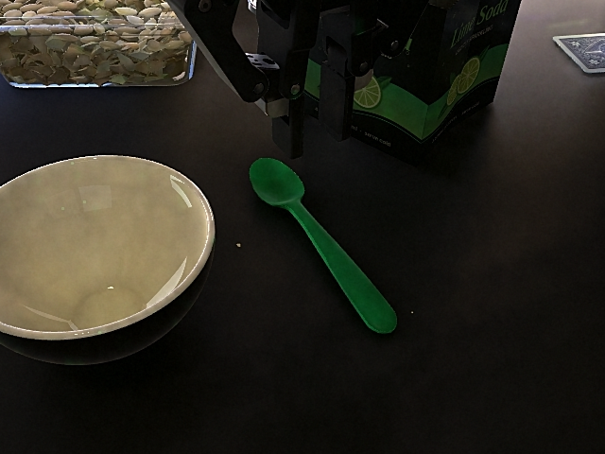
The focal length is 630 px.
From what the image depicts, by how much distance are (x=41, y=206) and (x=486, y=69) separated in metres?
0.313

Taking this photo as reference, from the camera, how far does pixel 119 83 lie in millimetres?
486

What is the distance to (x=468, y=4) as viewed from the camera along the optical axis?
1.242 feet

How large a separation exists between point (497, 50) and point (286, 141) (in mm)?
216

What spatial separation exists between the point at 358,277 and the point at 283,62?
126 millimetres

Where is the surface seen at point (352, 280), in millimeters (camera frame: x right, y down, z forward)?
(27, 29, 342)

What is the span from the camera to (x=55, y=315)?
1.017ft

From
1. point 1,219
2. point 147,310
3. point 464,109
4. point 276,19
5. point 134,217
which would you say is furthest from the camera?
point 464,109

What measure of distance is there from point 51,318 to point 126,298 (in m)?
0.038

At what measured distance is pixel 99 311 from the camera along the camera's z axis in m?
0.324

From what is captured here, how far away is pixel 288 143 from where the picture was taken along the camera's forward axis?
0.312 meters

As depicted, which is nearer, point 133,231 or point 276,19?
point 276,19

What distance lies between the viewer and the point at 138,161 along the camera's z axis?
0.318 meters

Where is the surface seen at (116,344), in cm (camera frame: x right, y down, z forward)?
(-7.4, 4.7, 25.1)

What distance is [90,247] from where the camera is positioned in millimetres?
331

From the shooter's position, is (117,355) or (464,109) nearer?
(117,355)

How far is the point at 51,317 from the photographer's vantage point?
30.7 cm
